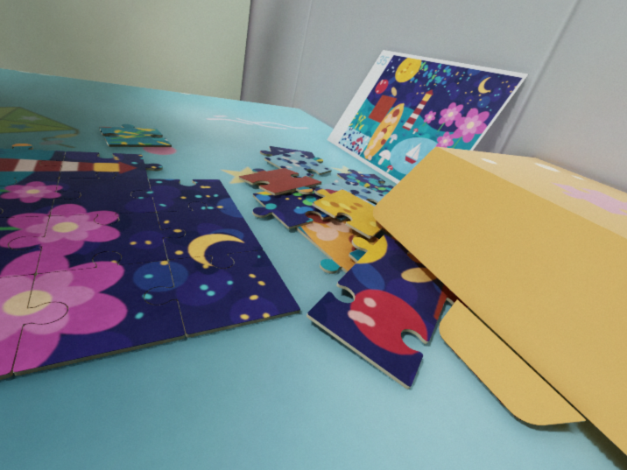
Please report the distance between the lens and the picture card located at (422, 118). Answer in centimetres. Just the number. Answer: 31.5
Please report the distance between the lens and point (377, 199). Answer in centimetres. Just the number. Answer: 25.9
Please report the distance between the lens and point (225, 101). Answer in centimetres. Just the number. Answer: 48.4
Please report the distance between the lens and point (177, 115). Answer in centimetres. Just the number. Answer: 36.0
Please report the distance between the lens and point (536, 256). Answer in centimetres. Just the number. Answer: 14.1
Please report the distance between the lens and point (432, 190). Answer in centimetres. Just the number. Answer: 19.0
